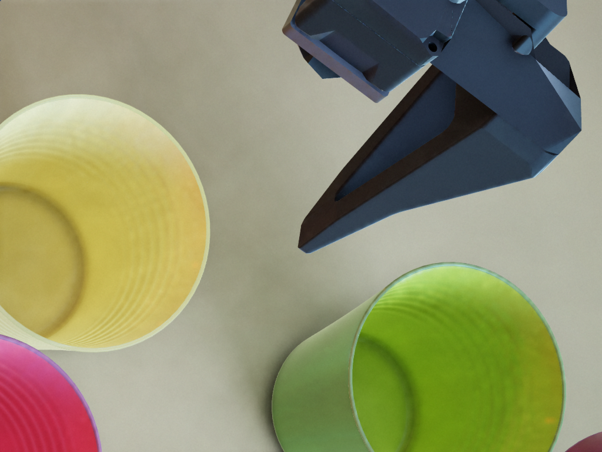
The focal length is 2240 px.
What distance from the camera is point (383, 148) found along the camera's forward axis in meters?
0.577

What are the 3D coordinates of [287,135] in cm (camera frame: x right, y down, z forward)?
(-0.5, -3.2, 78.2)

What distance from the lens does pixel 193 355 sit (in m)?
0.754

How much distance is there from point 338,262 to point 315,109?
0.054m

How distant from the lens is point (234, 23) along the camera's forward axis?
78.1 cm

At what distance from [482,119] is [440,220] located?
27.6cm

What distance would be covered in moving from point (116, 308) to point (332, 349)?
2.72 inches

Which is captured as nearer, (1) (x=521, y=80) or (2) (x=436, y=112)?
(1) (x=521, y=80)

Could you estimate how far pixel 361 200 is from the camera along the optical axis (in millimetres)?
558

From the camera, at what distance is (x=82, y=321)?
71.9cm

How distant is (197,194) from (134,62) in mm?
104

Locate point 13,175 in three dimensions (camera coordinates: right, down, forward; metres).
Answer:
(-0.093, -0.016, 0.724)

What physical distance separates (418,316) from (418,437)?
0.049m

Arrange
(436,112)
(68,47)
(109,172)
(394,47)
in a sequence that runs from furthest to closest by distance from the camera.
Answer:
(68,47) > (109,172) > (436,112) > (394,47)

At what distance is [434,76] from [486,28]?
0.202 feet

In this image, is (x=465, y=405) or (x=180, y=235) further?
(x=465, y=405)

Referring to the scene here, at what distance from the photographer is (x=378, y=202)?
55.4 cm

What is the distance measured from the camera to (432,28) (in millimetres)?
435

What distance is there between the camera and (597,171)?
2.731 feet

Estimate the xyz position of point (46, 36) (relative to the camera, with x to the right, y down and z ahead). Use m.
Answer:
(-0.085, -0.063, 0.751)

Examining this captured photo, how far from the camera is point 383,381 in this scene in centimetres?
77.8

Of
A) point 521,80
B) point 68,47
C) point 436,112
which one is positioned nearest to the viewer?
point 521,80

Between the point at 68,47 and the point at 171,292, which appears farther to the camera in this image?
the point at 68,47
